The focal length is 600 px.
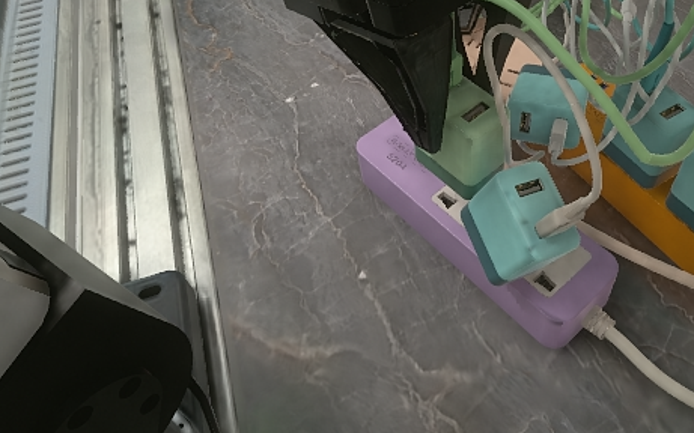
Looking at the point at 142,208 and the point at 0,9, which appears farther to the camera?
the point at 0,9

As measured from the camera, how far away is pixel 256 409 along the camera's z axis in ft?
0.996

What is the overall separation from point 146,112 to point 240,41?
0.091 metres

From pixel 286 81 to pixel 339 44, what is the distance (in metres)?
0.197

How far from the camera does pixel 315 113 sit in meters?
0.413

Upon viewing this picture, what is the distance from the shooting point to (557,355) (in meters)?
0.291

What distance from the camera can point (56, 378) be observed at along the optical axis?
0.517 feet

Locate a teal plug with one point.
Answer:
[497,221]

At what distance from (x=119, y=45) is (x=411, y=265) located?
0.316 m

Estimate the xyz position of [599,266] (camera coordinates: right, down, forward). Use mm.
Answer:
(123, 25, 279)

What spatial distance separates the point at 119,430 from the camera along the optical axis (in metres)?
0.180

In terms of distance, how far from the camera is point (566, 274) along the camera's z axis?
0.280 metres

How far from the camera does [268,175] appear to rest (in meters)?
0.388

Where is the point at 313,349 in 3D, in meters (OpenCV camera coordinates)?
(-0.015, 0.067, 0.316)

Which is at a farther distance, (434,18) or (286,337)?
(286,337)

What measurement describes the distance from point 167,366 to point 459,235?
161 millimetres

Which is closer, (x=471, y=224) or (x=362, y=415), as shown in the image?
(x=471, y=224)

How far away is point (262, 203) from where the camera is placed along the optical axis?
375 millimetres
